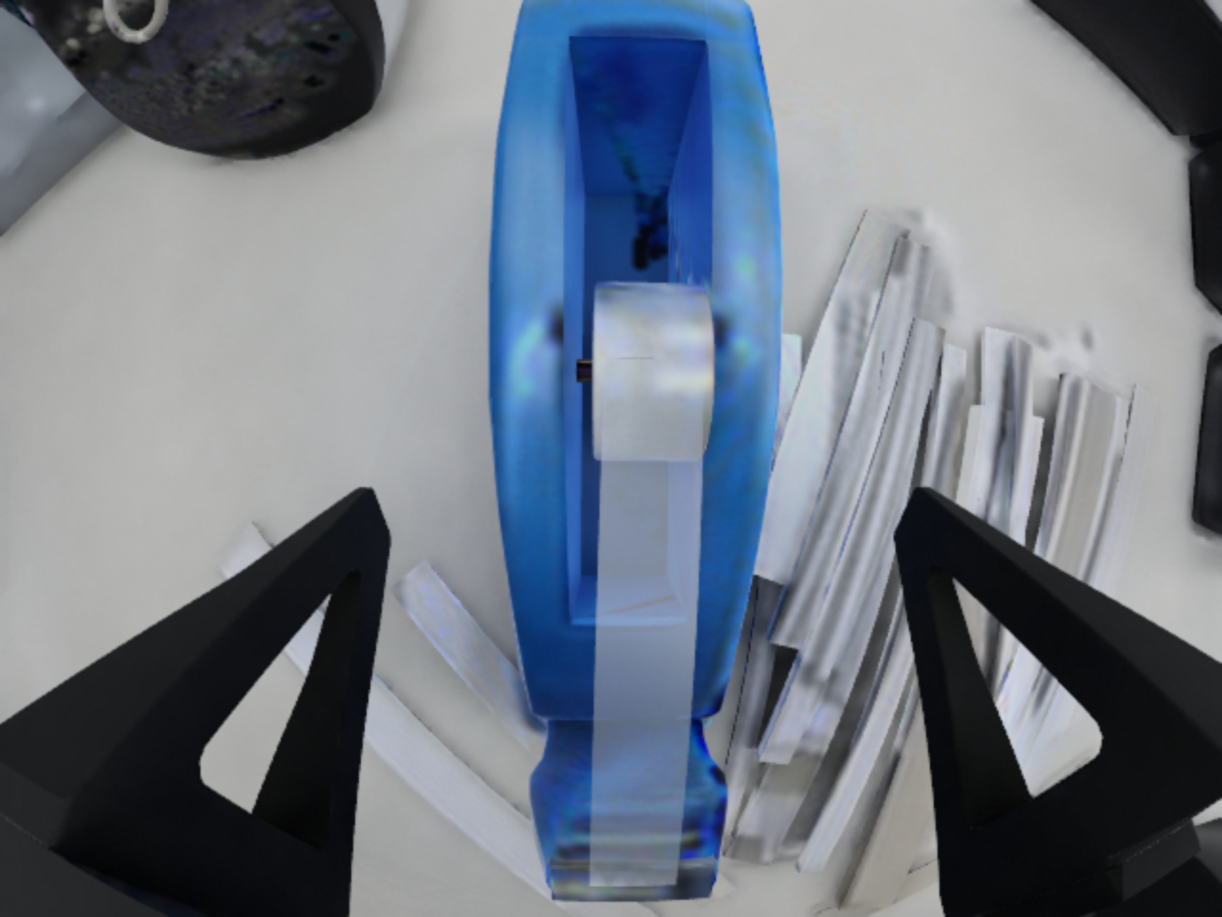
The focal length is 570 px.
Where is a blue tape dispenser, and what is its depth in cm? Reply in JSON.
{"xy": [636, 241], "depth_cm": 18.2}
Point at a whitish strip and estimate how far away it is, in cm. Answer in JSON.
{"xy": [449, 629], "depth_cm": 19.8}
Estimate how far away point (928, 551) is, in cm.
9.0
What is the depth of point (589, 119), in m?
0.132
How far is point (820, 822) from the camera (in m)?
0.184
